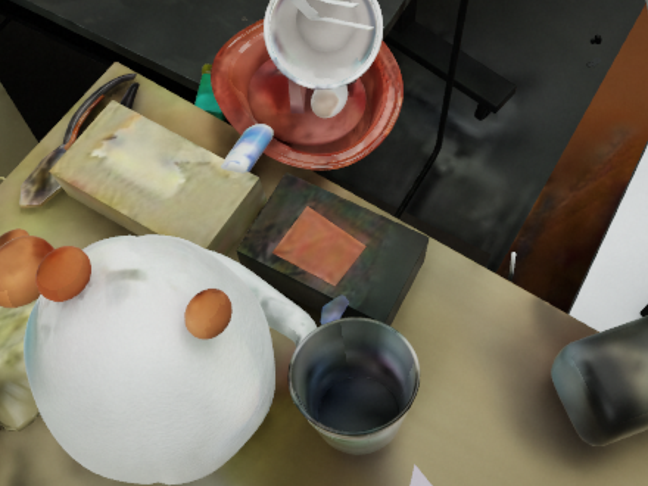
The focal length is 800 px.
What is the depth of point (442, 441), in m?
0.622
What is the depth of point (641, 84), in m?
1.671
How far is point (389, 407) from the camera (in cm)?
63.0
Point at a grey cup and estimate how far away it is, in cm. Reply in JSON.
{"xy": [374, 361], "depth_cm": 60.6}
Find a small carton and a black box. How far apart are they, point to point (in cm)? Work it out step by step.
Small carton: pixel (184, 193), depth ≈ 67.5 cm
Black box: pixel (323, 234), depth ≈ 65.0 cm
Difference in the image plane ≈ 12.2 cm
Depth difference = 67.5 - 65.0 = 2.5 cm
Total distance = √(difference in the image plane² + depth difference²) = √(12.2² + 2.5²) = 12.5 cm
